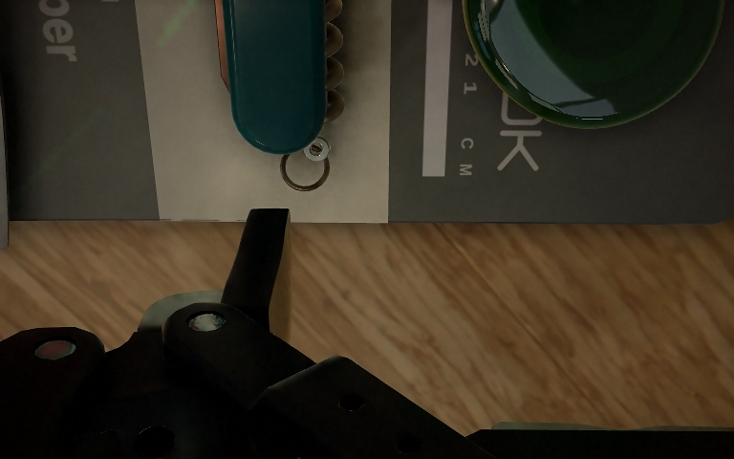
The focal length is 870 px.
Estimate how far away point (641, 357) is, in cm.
23.0
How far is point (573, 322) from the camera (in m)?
0.225
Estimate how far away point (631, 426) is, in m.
0.239
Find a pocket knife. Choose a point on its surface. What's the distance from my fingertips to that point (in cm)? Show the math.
Where the fingertips would meet: pixel (509, 229), depth ≈ 17.2 cm
Pocket knife: pixel (296, 81), depth ≈ 17.6 cm
Forward = object depth - fingertip depth = 17.6 - 17.2 = 0.4 cm
Right of the fingertips ≈ -4.3 cm
Down from the fingertips ≈ -3.0 cm
Total distance = √(forward² + right² + down²) = √(0.4² + (-4.3)² + (-3.0)²) = 5.3 cm
